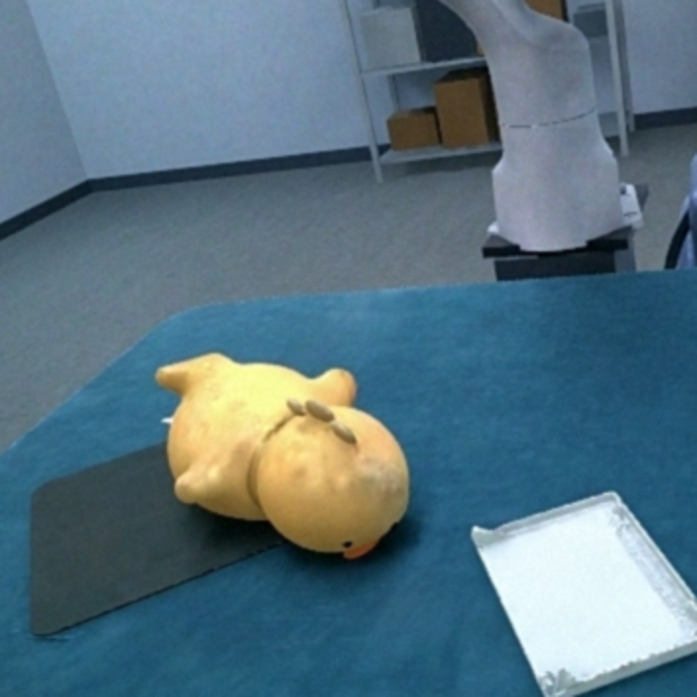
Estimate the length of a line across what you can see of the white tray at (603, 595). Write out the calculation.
Real size ~ 9.8 cm
Edge pixels: (508, 617), (667, 559)
Apparent size = sqrt((667 - 508)**2 + (617 - 559)**2) = 169 px
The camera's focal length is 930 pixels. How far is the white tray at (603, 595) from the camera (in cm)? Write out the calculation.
Distance from the camera = focal length * real size / apparent size = 930 * 9.8 / 169 = 53.9 cm
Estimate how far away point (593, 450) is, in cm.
67.0
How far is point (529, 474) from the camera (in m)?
0.656
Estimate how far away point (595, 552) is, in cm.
56.1
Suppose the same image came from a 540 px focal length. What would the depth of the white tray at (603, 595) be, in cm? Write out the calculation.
Distance from the camera = focal length * real size / apparent size = 540 * 9.8 / 169 = 31.3 cm
